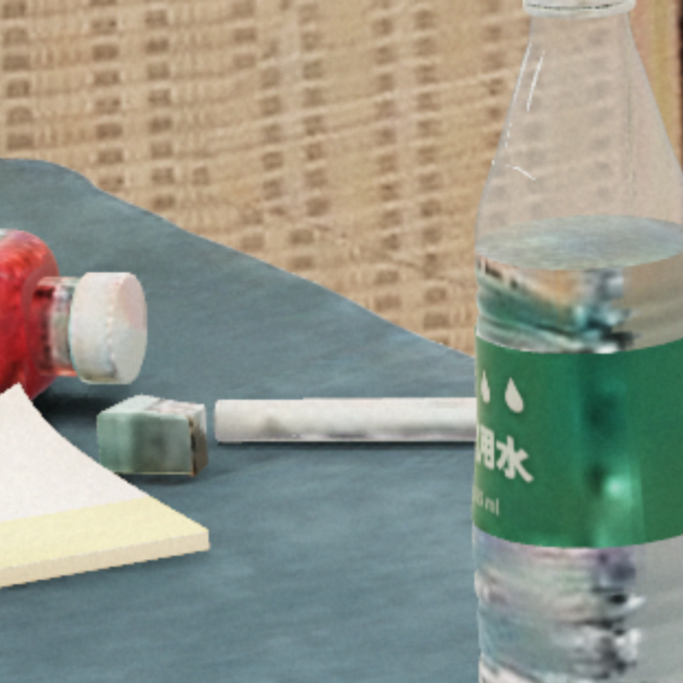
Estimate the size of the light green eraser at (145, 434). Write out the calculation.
Real size ~ 3.6 cm
Opposite edges: (99, 433), (206, 437)
Size in pixels = sqrt((206 - 99)**2 + (437 - 433)**2) = 107 px
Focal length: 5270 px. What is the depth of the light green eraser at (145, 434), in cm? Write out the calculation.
Depth = focal length * real size / size in pixels = 5270 * 3.6 / 107 = 177.3 cm
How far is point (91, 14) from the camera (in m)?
2.355
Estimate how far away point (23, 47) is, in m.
2.351
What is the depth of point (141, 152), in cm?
237.8
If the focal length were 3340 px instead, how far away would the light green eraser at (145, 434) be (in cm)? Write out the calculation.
Depth = focal length * real size / size in pixels = 3340 * 3.6 / 107 = 112.4 cm
